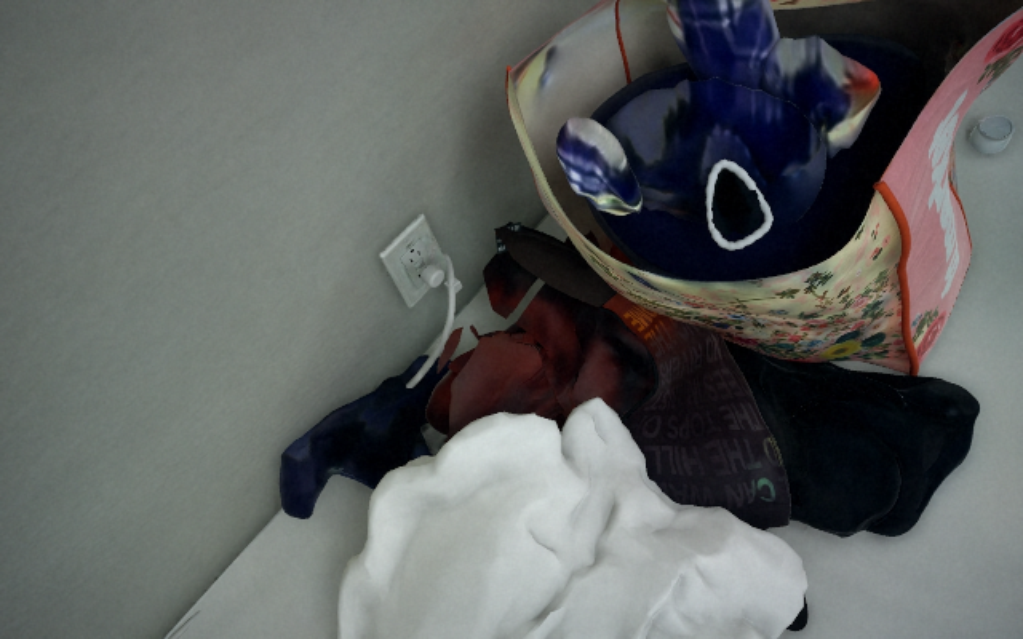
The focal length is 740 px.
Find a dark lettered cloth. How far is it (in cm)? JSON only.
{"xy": [688, 424], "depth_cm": 76.5}
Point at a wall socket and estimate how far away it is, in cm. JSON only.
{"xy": [400, 267], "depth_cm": 82.5}
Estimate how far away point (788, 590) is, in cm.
67.4
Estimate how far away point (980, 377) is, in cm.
83.7
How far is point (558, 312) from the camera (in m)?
0.83
